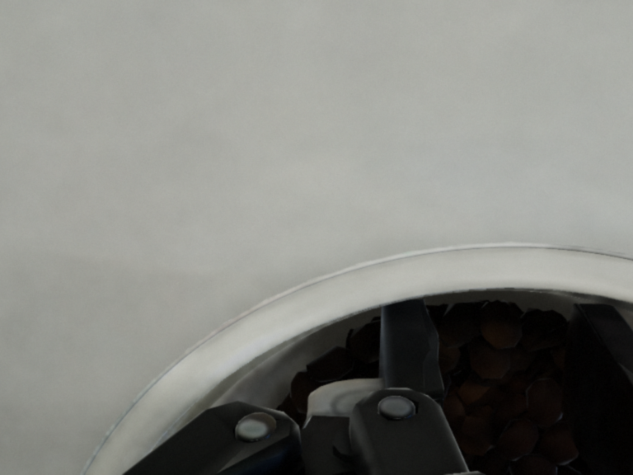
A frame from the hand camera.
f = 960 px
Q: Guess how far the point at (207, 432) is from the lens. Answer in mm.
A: 118 millimeters
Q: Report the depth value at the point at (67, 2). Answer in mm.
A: 187 millimeters
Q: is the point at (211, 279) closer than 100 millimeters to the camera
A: nope
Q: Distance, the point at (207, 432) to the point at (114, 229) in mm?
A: 93 millimeters
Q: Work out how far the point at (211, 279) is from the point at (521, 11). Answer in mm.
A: 84 millimeters
